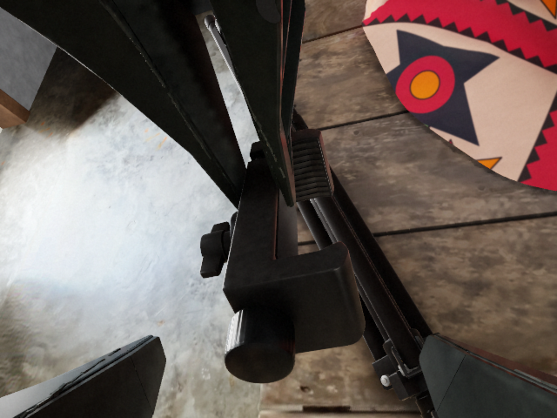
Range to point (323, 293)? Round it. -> about 9 centimetres
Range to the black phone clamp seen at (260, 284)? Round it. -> about 9 centimetres
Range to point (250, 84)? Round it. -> about 10 centimetres
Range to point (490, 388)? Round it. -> about 7 centimetres
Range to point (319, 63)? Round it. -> about 48 centimetres
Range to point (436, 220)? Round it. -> about 33 centimetres
